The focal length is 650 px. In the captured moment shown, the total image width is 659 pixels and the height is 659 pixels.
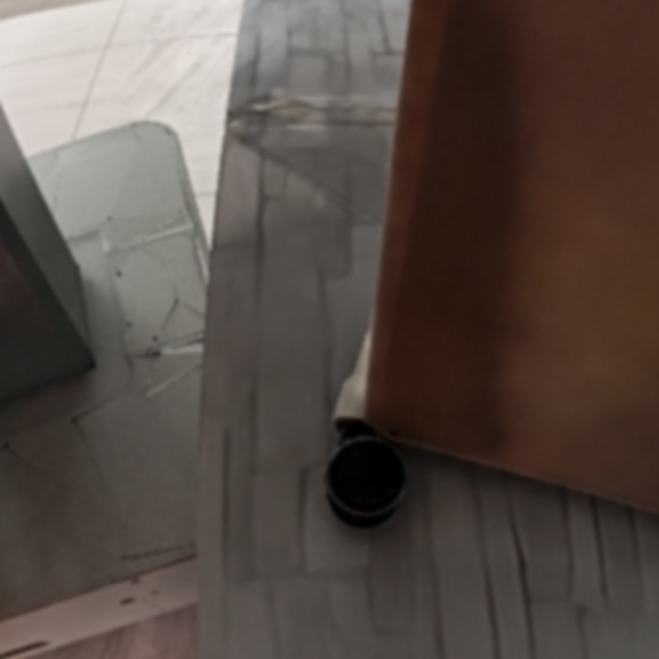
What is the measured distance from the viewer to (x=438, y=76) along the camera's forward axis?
0.349 ft

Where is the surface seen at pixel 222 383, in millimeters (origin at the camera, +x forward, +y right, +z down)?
(279, -46, 23)

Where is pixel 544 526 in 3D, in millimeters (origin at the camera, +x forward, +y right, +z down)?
(246, 88, 78)

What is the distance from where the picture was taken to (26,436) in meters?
0.514

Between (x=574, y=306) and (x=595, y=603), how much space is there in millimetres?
149

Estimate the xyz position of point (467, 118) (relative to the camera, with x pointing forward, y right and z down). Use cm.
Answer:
(11.2, 2.3, -3.9)

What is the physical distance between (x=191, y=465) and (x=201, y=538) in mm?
268

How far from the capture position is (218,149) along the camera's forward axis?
101.8cm

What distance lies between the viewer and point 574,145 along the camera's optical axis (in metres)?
0.109

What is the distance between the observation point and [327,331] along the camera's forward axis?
0.962ft

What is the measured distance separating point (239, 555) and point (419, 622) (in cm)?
7.5

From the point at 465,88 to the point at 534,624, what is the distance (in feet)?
0.664

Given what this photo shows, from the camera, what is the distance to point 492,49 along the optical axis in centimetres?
9.8

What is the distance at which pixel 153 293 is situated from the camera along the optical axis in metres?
0.586

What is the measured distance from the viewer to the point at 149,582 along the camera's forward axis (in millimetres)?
484

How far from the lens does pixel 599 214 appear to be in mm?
120
